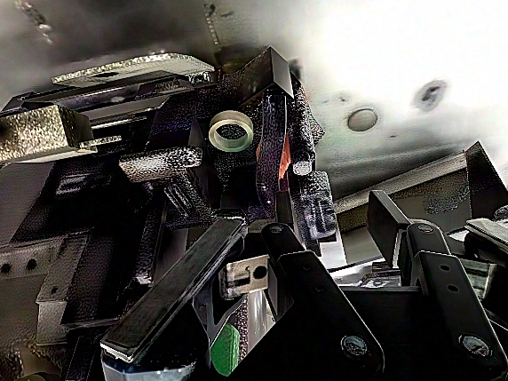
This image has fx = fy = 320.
How wide must the gripper open to fit around the cream ring seen at x=242, y=142 in centimeters?
3.2 cm
What's the z-distance of the cream ring seen at x=242, y=142 from the camera in centimeters?
24.4 cm
